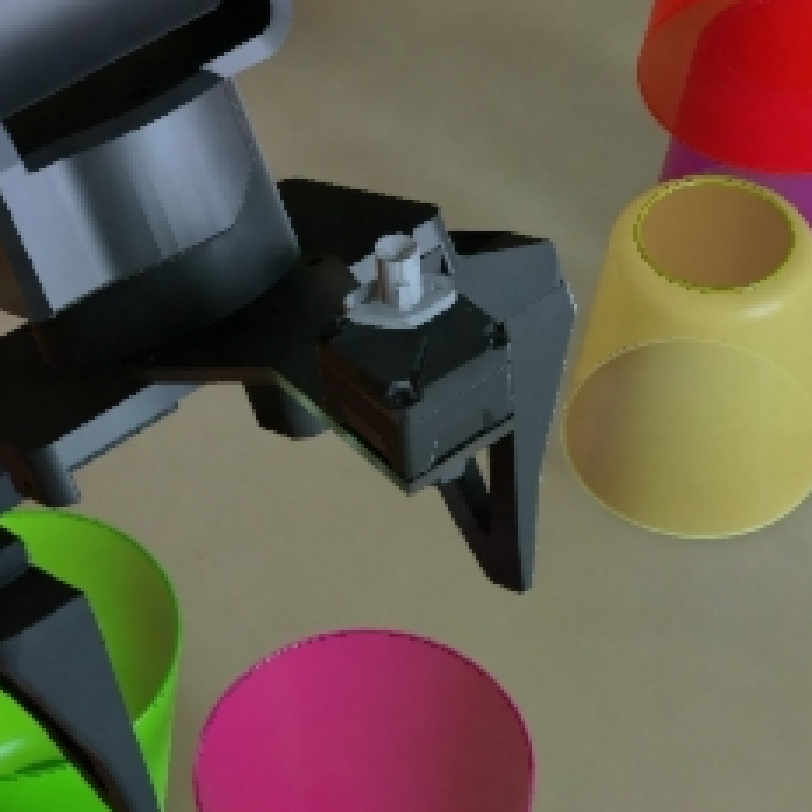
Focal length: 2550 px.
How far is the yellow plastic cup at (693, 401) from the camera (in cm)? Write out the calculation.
Physical size ≈ 10.4 cm
Opposite edges: (693, 175), (693, 538)
Size in the image = 538 − 175 = 363 px
Distance from the camera = focal length × physical size ÷ size in the image = 2550 × 10.4 ÷ 363 = 73.1 cm
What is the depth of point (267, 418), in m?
0.514
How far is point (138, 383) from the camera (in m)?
0.490
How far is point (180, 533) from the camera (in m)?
0.731
